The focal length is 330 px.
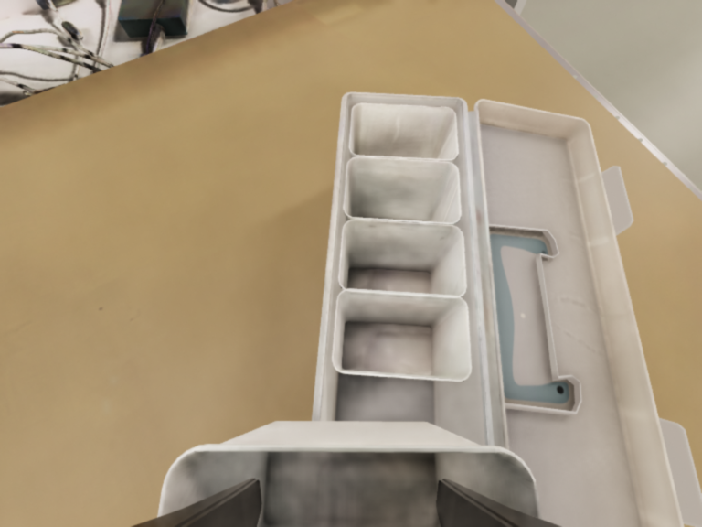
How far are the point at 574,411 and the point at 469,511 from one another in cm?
19.3

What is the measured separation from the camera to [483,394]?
0.198 m

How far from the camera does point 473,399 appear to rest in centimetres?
21.1

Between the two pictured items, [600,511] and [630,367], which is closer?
[600,511]

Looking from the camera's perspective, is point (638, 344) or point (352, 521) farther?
point (638, 344)

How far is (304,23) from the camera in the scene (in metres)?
0.456

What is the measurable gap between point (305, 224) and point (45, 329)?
0.269 meters

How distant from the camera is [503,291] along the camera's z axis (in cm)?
24.6

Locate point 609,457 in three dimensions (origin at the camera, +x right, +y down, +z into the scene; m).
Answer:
(0.172, 0.129, 0.218)

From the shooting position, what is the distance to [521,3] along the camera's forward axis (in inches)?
31.10

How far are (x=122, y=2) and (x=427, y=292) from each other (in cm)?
58.2

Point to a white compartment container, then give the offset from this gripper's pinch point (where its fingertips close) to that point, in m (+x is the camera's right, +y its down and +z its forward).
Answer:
(388, 184), offset (0.034, -0.143, 0.190)

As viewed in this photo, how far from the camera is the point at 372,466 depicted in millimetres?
160

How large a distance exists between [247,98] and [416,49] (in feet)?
0.776

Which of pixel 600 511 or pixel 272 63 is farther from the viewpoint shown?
pixel 272 63

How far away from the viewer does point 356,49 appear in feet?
1.453

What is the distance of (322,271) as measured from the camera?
13.17 inches

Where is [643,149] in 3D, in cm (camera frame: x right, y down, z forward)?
(34.7, -13.5, 38.8)
